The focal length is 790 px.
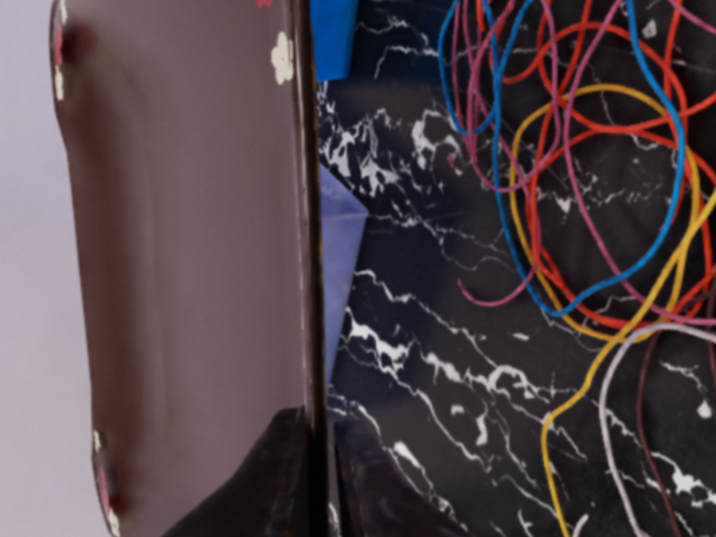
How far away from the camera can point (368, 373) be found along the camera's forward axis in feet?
1.60

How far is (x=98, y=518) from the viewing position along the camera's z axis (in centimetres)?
79.3

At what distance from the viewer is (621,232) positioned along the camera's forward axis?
1.000 feet

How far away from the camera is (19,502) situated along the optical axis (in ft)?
2.43

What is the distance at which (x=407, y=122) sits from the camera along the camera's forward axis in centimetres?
41.9

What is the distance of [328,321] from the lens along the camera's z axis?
0.50 meters

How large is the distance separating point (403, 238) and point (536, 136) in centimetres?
11.7

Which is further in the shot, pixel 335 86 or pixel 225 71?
pixel 335 86

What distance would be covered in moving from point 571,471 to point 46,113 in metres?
0.49

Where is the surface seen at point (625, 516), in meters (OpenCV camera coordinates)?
(0.108, 0.101, 0.321)

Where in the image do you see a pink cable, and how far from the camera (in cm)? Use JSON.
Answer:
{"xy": [473, 75], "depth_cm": 29.5}

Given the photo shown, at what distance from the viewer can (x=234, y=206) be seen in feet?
0.62

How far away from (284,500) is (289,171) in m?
0.08

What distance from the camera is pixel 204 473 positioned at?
0.23 m

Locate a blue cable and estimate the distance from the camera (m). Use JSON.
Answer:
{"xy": [680, 141], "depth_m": 0.266}

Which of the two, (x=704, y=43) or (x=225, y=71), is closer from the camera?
(x=225, y=71)

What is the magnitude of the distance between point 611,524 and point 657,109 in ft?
0.55

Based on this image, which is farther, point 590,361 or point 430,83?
point 430,83

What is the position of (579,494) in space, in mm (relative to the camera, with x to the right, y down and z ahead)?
(96, 98, 342)
